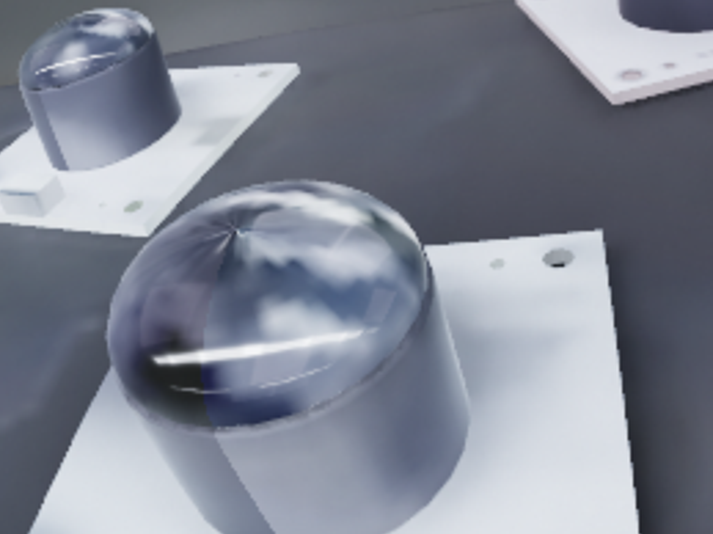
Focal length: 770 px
1. Which is the closer of the two, the domed module at pixel <378, 439> or the surface at <119, 127>?
the domed module at pixel <378, 439>
2. Measure the surface at <119, 127> to the domed module at pixel <378, 439>, straight line.
~7.0 cm
3. What depth does the camera see the surface at <527, 229> at?
~7.1 cm
4. How far away does the surface at <284, 458> sit from the point where this was shot?
~4.0 cm
5. From where this photo was taken, how far away is the surface at <535, 1>?
~11.1 cm
6. Estimate how far the surface at <527, 229> lies from the surface at <535, 1> in the physical scene.
~5.6 cm
